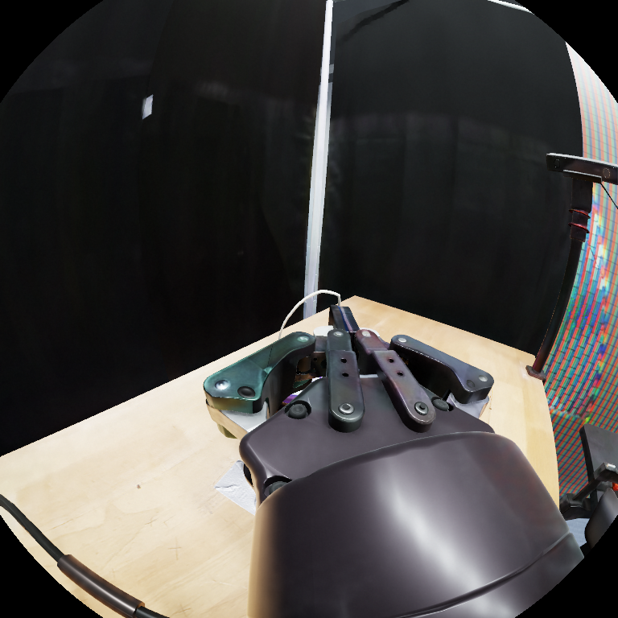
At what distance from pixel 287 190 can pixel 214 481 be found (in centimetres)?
78.5

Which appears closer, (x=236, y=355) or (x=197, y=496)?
(x=197, y=496)

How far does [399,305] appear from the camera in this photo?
792 mm

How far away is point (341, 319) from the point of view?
14.9 cm

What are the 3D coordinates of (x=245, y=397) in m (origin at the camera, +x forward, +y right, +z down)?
(0.081, -0.022, 0.030)

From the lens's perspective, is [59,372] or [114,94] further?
[59,372]

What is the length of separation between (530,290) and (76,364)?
1.24 metres

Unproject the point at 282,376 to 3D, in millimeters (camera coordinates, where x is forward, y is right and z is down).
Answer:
(105, -11, 29)

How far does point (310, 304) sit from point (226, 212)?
0.45 metres

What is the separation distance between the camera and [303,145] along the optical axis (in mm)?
725

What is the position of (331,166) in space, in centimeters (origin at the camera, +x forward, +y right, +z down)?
(86.4, 8.4, -54.1)

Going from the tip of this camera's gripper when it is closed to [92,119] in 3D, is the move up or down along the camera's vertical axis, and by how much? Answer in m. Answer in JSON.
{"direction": "up", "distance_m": 0.361}

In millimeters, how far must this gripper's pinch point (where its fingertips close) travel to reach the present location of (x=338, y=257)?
724

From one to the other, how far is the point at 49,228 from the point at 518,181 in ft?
3.75

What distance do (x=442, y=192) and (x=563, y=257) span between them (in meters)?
0.45

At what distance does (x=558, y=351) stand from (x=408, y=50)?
1198mm

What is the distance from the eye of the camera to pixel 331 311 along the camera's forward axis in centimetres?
16.0

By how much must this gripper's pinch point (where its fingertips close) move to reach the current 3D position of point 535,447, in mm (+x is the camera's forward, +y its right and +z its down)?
(69, 331, 206)

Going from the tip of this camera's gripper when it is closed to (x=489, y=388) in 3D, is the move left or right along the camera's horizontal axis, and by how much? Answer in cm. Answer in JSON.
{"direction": "right", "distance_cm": 5.8}

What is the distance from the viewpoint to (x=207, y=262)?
0.64m

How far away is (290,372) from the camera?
0.359 feet

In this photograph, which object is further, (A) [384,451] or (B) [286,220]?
(B) [286,220]

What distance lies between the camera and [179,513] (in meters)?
0.17

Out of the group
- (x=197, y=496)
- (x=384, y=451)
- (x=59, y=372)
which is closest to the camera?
(x=384, y=451)

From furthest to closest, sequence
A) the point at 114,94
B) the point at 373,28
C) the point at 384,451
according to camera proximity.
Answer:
the point at 373,28 > the point at 114,94 > the point at 384,451

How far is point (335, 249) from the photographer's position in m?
0.88

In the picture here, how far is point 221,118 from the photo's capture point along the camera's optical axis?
0.51 meters
